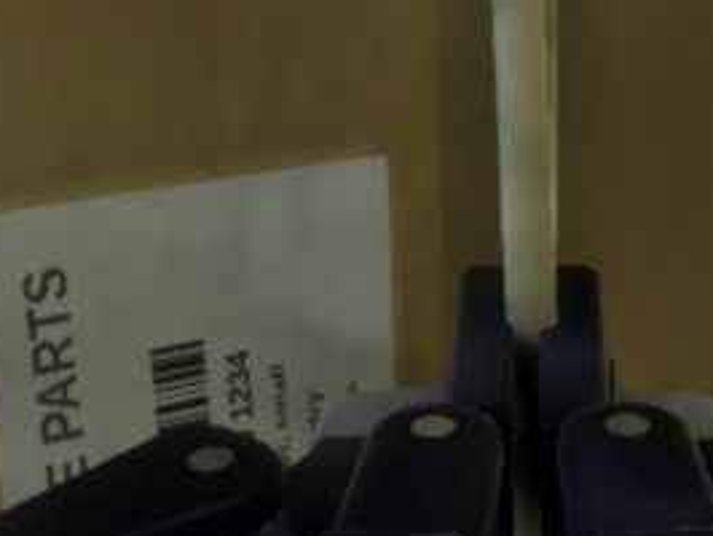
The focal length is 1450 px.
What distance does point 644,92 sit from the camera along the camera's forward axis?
0.634ft

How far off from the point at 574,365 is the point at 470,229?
0.164 feet

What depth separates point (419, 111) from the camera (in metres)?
0.182

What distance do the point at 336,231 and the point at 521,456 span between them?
41 millimetres

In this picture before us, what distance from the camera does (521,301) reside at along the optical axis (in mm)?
149

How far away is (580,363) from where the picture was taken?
0.143 m

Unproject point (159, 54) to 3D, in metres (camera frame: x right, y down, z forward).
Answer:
(-0.022, -0.024, 0.167)

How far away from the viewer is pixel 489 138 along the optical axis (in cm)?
18.7

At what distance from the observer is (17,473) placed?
178 mm

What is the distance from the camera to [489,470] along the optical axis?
0.122 metres

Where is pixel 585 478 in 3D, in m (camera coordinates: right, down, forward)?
(0.019, 0.017, 0.119)

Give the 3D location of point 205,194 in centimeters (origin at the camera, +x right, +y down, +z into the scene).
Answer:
(-1.8, -0.9, 17.4)

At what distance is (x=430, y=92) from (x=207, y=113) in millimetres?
28

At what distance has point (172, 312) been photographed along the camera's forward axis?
7.01 inches

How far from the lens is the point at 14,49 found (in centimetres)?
16.1
